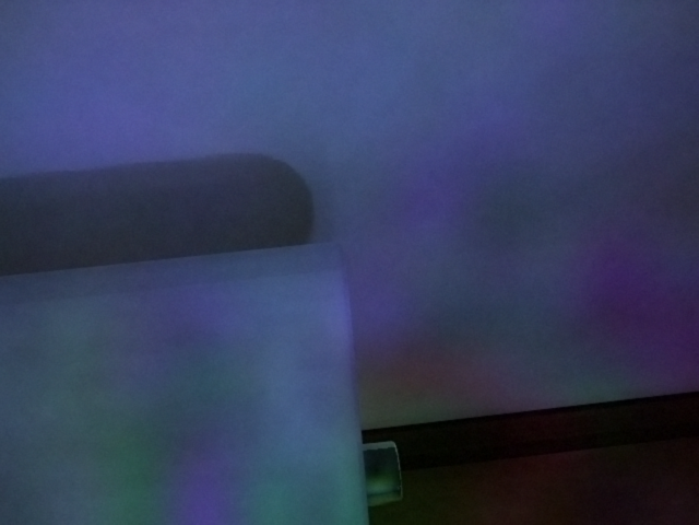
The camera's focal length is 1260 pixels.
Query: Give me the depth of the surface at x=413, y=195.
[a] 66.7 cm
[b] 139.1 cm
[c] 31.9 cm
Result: c
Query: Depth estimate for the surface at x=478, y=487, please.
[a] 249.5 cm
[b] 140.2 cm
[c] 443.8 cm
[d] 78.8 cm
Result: d
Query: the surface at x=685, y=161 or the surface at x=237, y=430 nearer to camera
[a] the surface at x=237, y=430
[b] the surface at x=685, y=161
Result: a
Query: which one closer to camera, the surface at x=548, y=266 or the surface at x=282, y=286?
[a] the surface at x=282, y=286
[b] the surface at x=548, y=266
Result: a
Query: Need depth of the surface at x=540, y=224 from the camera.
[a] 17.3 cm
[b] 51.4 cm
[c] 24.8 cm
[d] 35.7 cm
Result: d
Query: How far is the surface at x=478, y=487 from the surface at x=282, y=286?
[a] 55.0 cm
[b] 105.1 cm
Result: a
